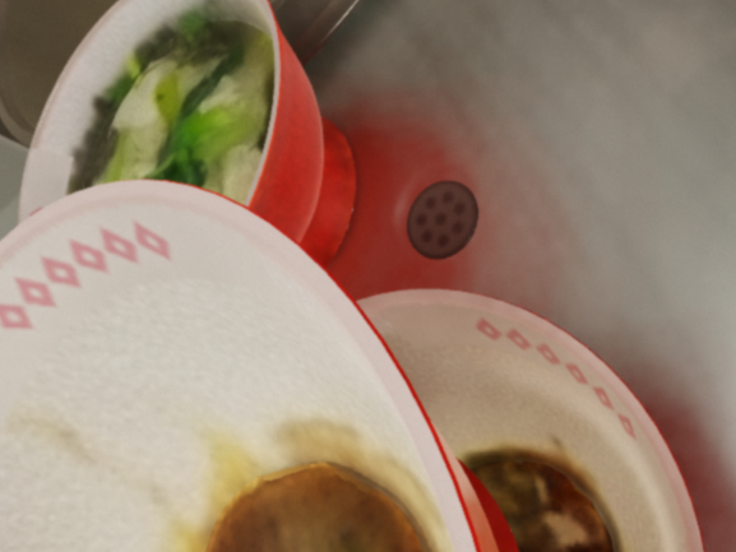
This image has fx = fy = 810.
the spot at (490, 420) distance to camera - 286 mm.
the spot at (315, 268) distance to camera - 114 mm.
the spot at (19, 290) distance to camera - 172 mm.
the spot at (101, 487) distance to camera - 210 mm.
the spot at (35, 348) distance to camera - 184 mm.
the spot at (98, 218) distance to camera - 153 mm.
